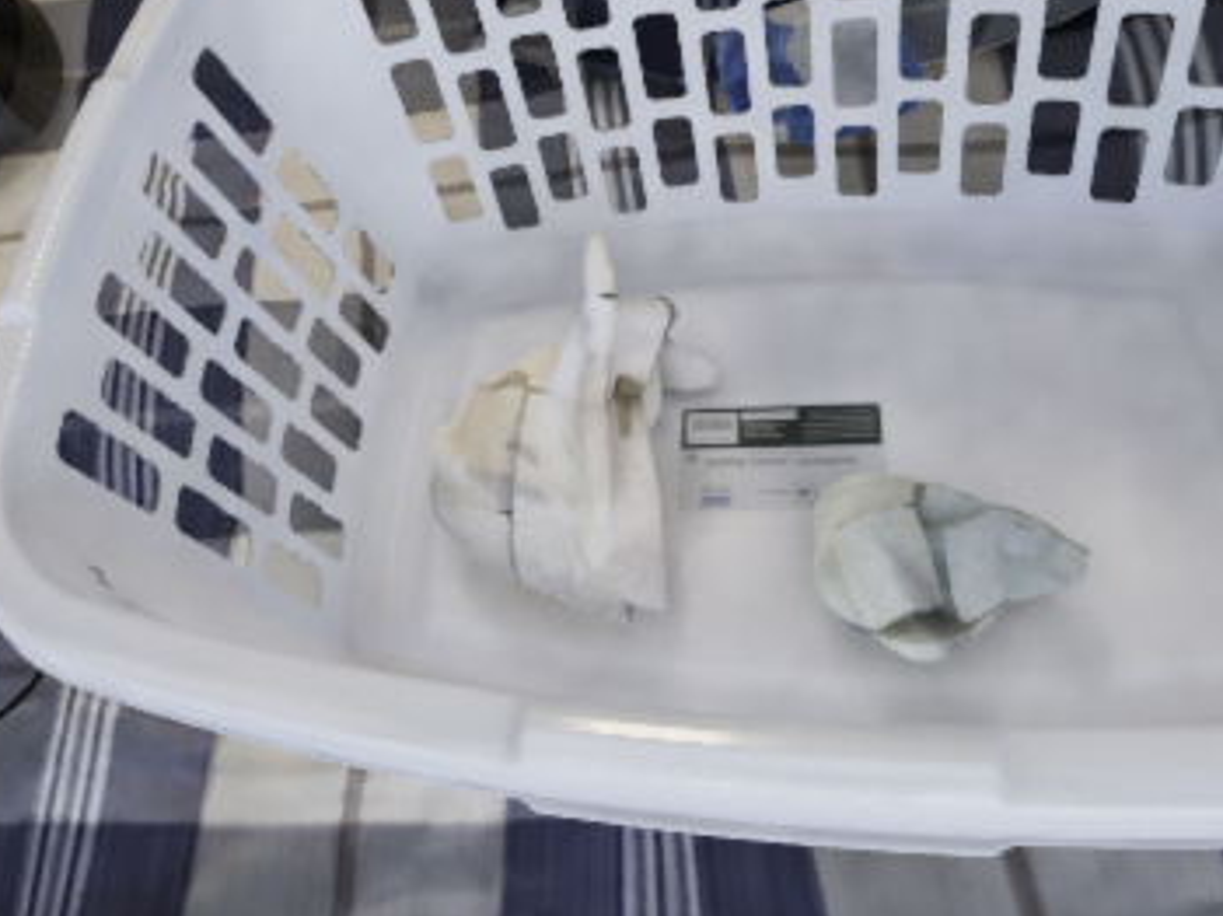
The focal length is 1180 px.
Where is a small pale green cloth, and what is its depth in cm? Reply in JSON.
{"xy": [868, 543], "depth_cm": 51.8}
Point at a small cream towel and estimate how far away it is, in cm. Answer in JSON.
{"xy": [581, 473], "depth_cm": 55.9}
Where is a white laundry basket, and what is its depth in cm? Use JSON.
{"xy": [927, 302], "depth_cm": 65.0}
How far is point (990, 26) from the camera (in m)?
0.72
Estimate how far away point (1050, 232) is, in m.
0.65
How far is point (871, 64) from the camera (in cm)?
67.5
